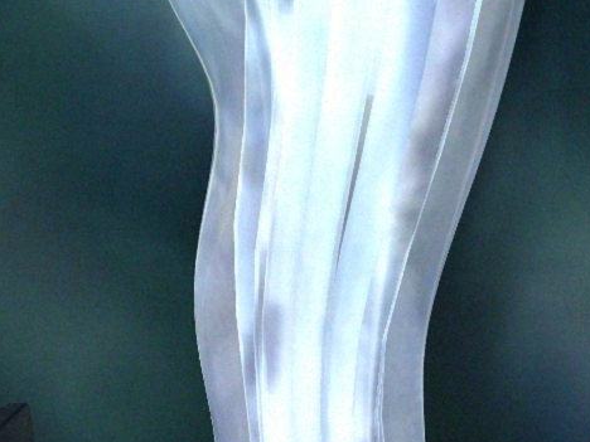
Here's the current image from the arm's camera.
Please compute the straight-line distance between the surface at 494,247 and the surface at 17,205. I need it in cm. -> 9.6 cm.
distance from camera to the surface at 72,358, in cm? -> 19.9 cm.
If I'm looking through this camera, how far away is the surface at 120,197, in cm? -> 18.4 cm.
